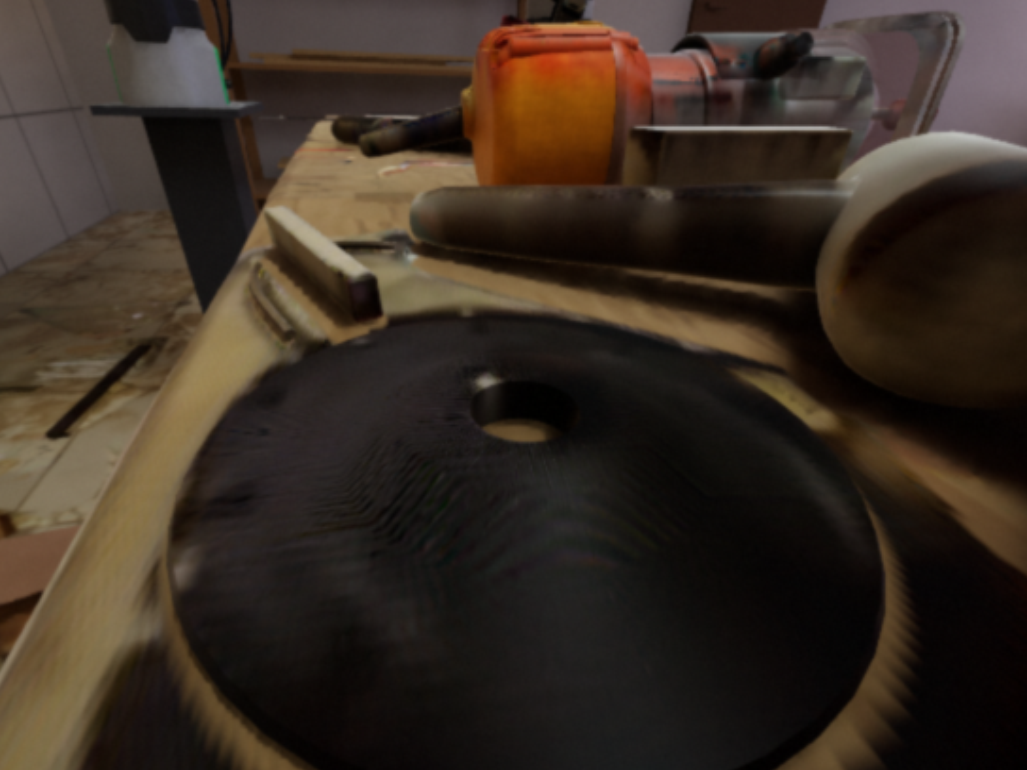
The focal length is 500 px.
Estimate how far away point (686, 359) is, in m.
0.111
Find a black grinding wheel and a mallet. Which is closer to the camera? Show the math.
Black grinding wheel: pixel (412, 648), depth ≈ 5.3 cm
Mallet: pixel (976, 318), depth ≈ 8.5 cm
Compare the depths: 5.3 < 8.5
Closer: black grinding wheel
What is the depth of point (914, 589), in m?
0.066
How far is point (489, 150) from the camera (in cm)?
21.2
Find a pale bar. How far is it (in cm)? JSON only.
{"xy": [353, 285], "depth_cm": 12.3}
